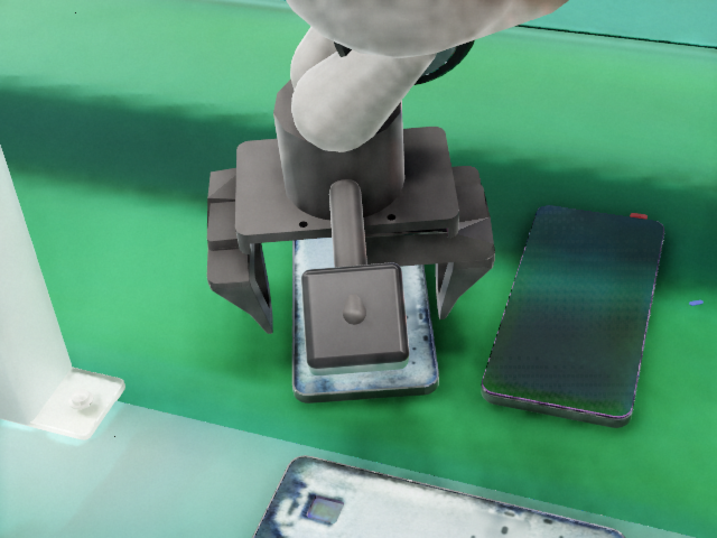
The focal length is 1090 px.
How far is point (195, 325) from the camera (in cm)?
62.3
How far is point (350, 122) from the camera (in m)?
0.446
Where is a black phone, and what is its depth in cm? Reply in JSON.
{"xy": [594, 290], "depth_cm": 61.1}
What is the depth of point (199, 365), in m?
0.598
